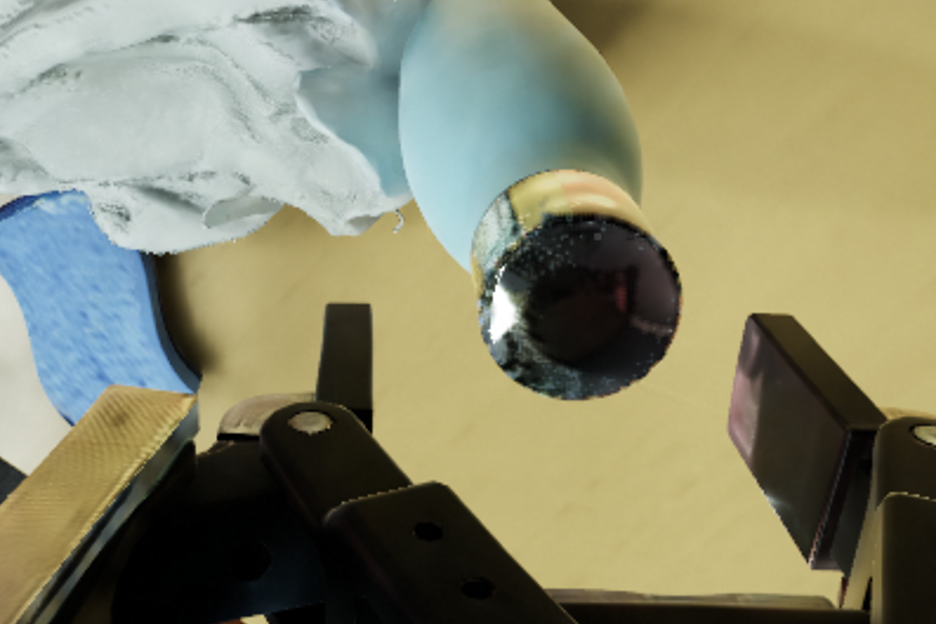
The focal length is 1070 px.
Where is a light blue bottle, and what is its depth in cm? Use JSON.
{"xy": [496, 109], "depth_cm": 25.1}
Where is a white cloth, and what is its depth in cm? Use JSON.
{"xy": [154, 50], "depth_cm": 38.6}
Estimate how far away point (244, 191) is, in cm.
40.7
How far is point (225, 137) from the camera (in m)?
0.409
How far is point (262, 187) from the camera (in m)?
0.407
